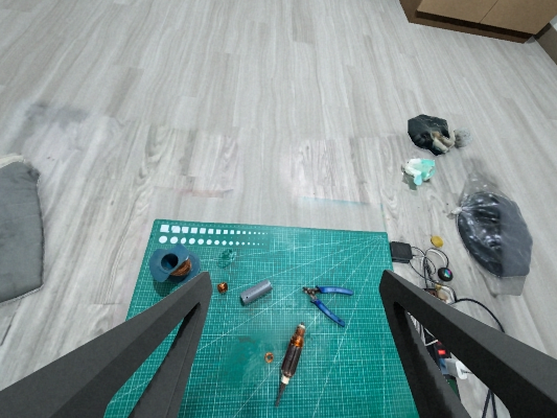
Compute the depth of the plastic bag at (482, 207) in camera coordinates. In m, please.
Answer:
About 0.88 meters
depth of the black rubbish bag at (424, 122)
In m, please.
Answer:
About 1.10 meters
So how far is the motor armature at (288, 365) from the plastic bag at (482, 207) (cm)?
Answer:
About 107 centimeters
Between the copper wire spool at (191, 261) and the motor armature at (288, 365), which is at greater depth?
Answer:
The copper wire spool
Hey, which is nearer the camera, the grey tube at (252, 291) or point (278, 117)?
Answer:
The grey tube at (252, 291)
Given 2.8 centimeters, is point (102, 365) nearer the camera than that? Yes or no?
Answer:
No
